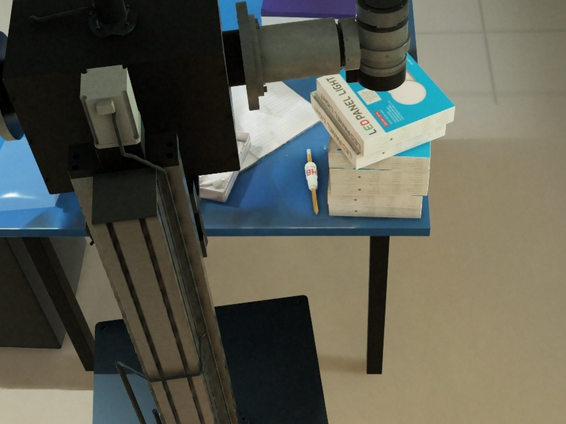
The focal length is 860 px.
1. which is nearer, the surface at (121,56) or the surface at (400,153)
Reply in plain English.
Comparing how far the surface at (121,56) and the surface at (400,153) are from the camera, the nearer is the surface at (121,56).
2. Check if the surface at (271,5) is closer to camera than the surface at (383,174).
No
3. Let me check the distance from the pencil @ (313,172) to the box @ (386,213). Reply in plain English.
The vector from the pencil @ (313,172) to the box @ (386,213) has a length of 0.17 m.
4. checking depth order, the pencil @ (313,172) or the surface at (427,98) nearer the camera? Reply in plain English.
Of the pencil @ (313,172) and the surface at (427,98), the shallower in depth is the surface at (427,98).
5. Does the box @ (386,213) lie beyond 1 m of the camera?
Yes
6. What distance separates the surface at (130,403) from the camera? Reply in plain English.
Along the camera's viewing axis, the surface at (130,403) is 1.87 m out.
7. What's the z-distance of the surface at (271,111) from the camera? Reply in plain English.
The scene depth at the surface at (271,111) is 1.84 m.
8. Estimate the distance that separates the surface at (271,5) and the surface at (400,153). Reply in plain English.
The distance of the surface at (271,5) from the surface at (400,153) is about 0.52 m.
